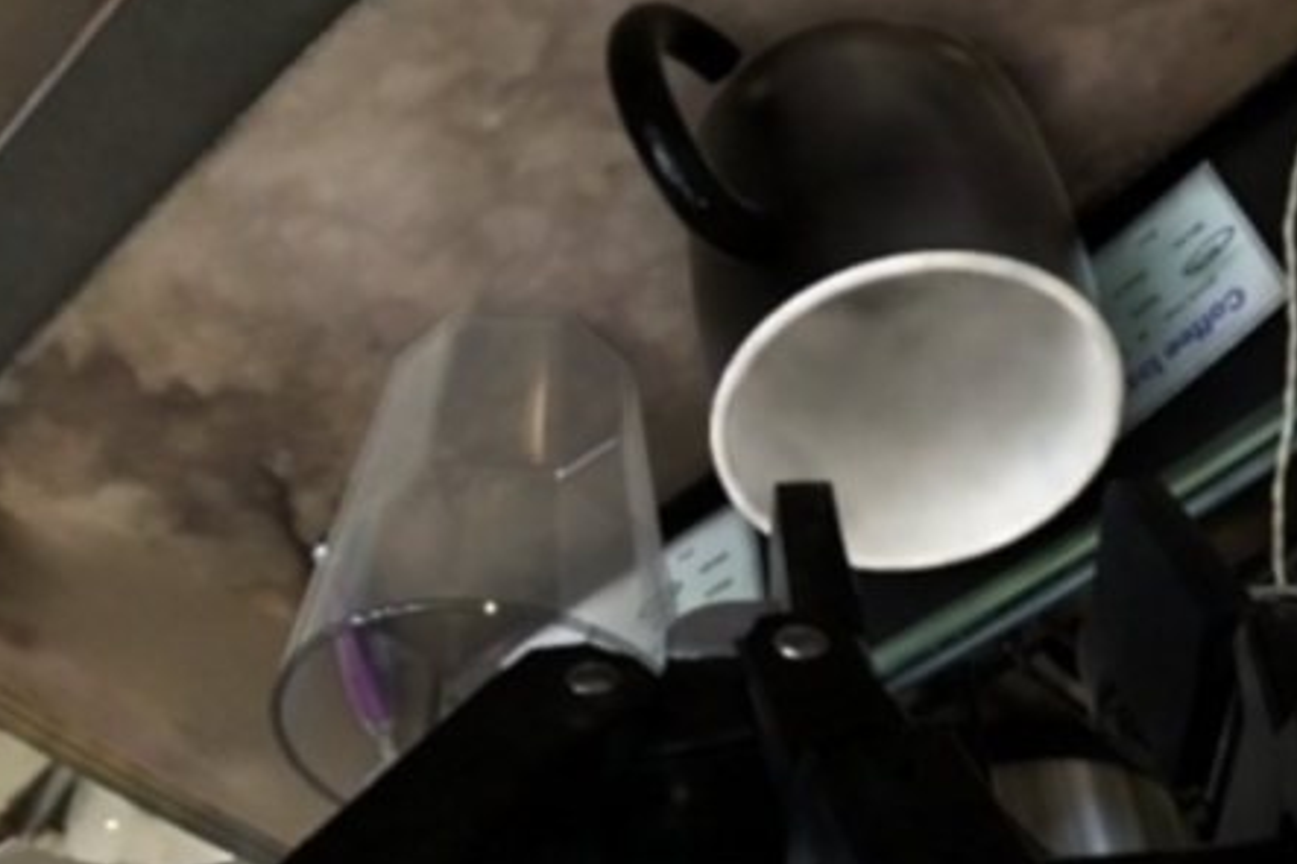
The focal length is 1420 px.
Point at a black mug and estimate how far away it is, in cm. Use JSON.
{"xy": [955, 417], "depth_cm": 32.5}
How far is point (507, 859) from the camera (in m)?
0.10
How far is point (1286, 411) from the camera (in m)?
0.27
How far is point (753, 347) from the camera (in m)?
0.26
